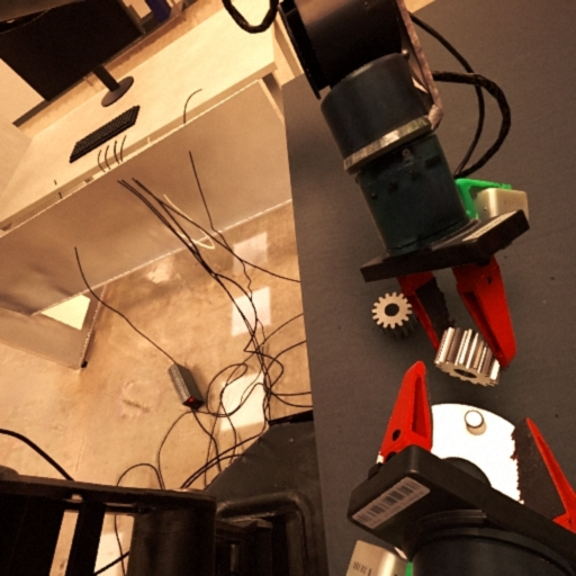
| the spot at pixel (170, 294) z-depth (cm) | 210.9 |
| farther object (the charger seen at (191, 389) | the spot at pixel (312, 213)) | charger seen at (191, 389) |
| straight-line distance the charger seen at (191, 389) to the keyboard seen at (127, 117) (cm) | 112.5 |
